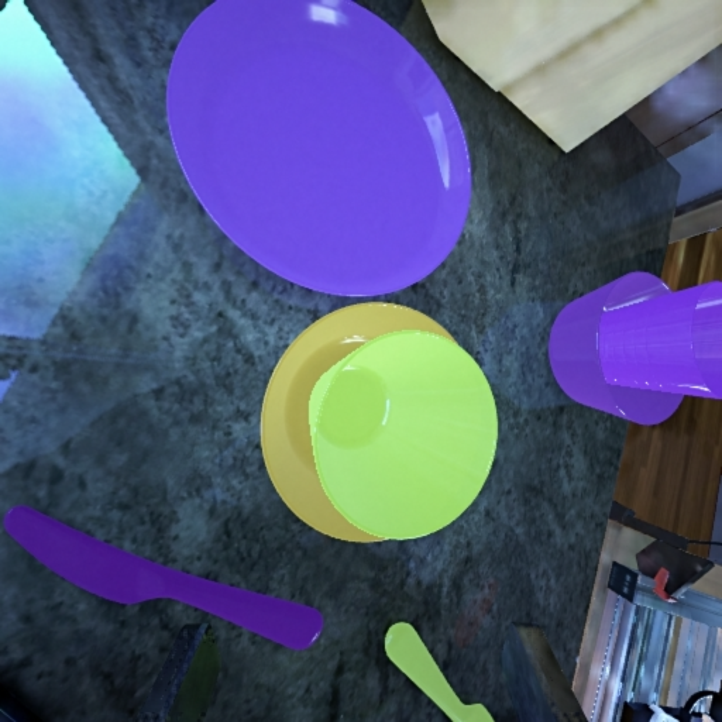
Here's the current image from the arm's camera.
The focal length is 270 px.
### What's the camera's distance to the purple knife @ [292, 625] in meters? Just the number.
0.16

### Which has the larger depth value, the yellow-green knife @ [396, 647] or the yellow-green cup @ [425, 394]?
yellow-green knife

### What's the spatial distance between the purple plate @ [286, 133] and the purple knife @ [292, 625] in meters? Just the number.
0.30

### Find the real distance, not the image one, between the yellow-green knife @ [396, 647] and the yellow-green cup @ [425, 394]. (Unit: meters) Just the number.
0.17

